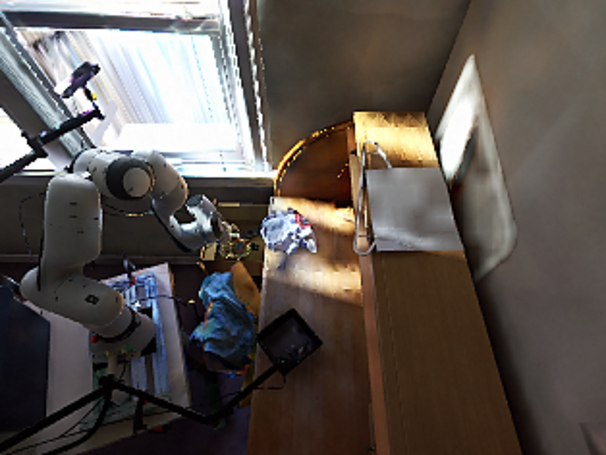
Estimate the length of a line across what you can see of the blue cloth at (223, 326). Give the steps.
Real size ≈ 32.7 cm
Edge pixels: (220, 360), (228, 272)
Size in the image = √((228 - 220)² + (360 - 272)²) = 88 px
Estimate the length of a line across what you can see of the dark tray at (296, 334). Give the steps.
Real size ≈ 17.8 cm
Edge pixels: (268, 357), (307, 324)
Size in the image = √((307 - 268)² + (357 - 324)²) = 51 px
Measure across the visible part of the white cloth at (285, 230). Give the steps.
Real size ≈ 21.8 cm
Edge pixels: (262, 233), (312, 228)
Size in the image = √((312 - 262)² + (233 - 228)²) = 50 px
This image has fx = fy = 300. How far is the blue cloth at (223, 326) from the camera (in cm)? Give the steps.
Distance from the camera = focal length · real size / size in the image = 300 · 32.7 / 88 = 111.5 cm
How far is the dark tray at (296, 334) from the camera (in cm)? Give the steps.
Distance from the camera = focal length · real size / size in the image = 300 · 17.8 / 51 = 104.7 cm
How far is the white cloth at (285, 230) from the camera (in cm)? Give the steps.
Distance from the camera = focal length · real size / size in the image = 300 · 21.8 / 50 = 130.8 cm
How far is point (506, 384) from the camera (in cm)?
65.2
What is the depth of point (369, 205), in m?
0.802
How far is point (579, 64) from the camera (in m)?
0.488
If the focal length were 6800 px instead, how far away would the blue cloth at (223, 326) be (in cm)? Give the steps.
Distance from the camera = focal length · real size / size in the image = 6800 · 32.7 / 88 = 2526.8 cm
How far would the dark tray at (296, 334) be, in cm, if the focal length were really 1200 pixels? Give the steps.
Distance from the camera = focal length · real size / size in the image = 1200 · 17.8 / 51 = 418.8 cm
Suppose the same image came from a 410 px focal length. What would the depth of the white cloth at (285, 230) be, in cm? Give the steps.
Distance from the camera = focal length · real size / size in the image = 410 · 21.8 / 50 = 178.8 cm
